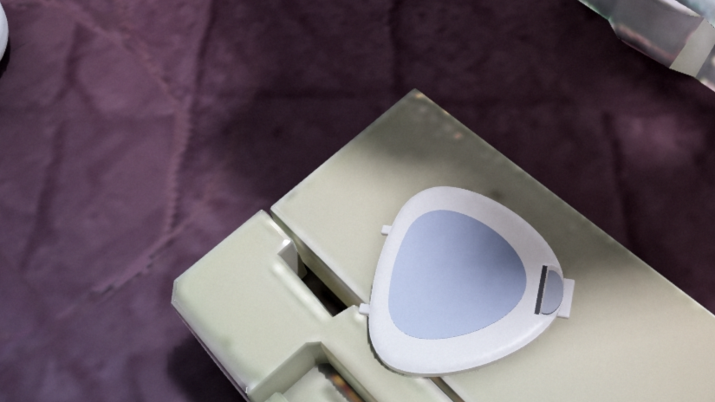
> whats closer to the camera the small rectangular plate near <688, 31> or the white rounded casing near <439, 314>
Comparing the small rectangular plate near <688, 31> with the white rounded casing near <439, 314>, the nearer to the camera is the white rounded casing.
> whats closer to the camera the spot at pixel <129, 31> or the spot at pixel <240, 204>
Comparing the spot at pixel <129, 31> with the spot at pixel <240, 204>, the nearer to the camera is the spot at pixel <240, 204>.
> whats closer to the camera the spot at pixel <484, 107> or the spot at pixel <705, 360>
Comparing the spot at pixel <484, 107> with the spot at pixel <705, 360>, the nearer to the camera is the spot at pixel <705, 360>.
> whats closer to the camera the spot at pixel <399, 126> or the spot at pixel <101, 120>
Comparing the spot at pixel <399, 126> with the spot at pixel <101, 120>, the nearer to the camera is the spot at pixel <399, 126>.
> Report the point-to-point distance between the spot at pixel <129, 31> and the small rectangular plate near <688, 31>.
Between the spot at pixel <129, 31> and the small rectangular plate near <688, 31>, the distance is 5.9 in.
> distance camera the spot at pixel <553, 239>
Measured from the camera, the spot at pixel <553, 239> is 6.0 in away.
